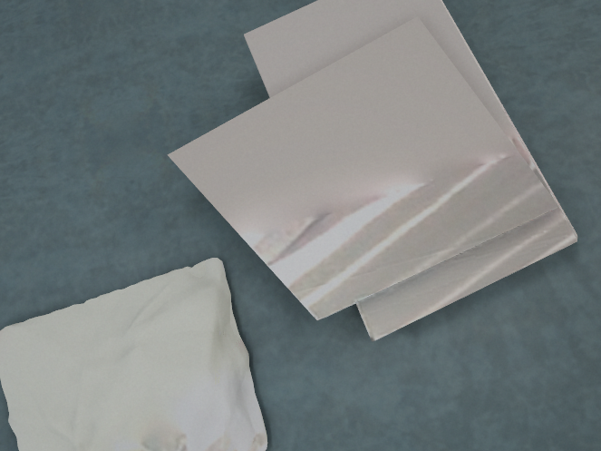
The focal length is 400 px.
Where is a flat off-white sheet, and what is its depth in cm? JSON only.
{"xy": [162, 358], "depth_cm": 24.1}
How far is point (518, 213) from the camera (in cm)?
20.3
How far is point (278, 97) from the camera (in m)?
0.226
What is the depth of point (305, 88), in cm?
22.6
